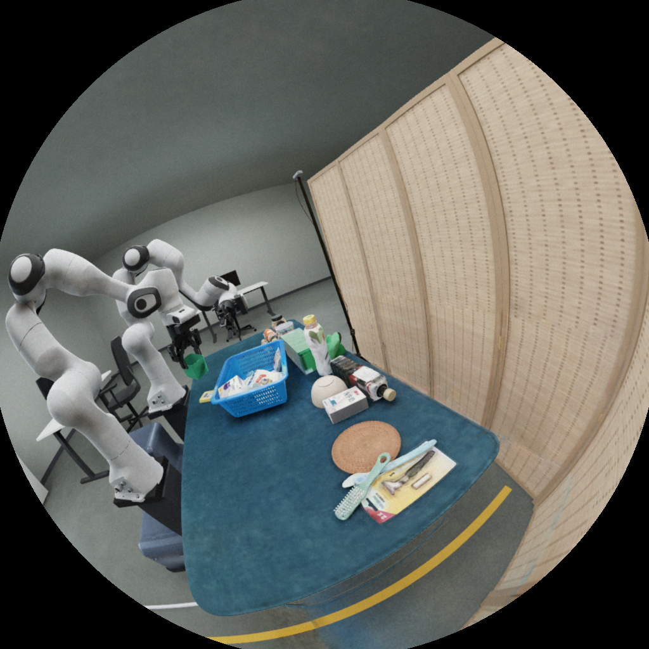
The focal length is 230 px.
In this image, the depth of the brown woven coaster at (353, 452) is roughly 18.0 inches.
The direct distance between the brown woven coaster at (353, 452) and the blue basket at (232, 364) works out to 26.0 inches.
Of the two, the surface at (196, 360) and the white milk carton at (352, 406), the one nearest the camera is the white milk carton at (352, 406).
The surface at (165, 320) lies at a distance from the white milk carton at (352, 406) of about 23.7 inches.
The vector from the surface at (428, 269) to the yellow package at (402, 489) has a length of 39.1 inches.
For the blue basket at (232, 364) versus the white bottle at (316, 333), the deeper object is the blue basket.
